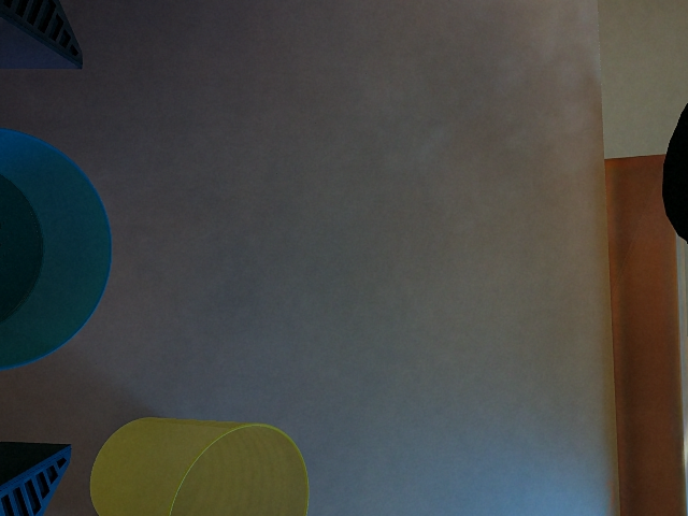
Operator: depth from camera for the spot at 11,448
I need it in centimeters. Return JSON.
Robot: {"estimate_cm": 18}
Operator: depth from camera for the spot at 3,453
I need it in centimeters. Return JSON.
Robot: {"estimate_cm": 17}
Operator: depth from camera for the spot at 19,501
I need it in centimeters. Return JSON.
Robot: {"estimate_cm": 16}
Operator: depth from camera for the spot at 24,59
I need it in centimeters. Return JSON.
Robot: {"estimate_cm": 17}
Operator: depth from camera for the spot at 674,190
I need it in centimeters. Return JSON.
Robot: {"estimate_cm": 23}
Operator: depth from camera for the spot at 1,491
I need it in centimeters. Return JSON.
Robot: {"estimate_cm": 15}
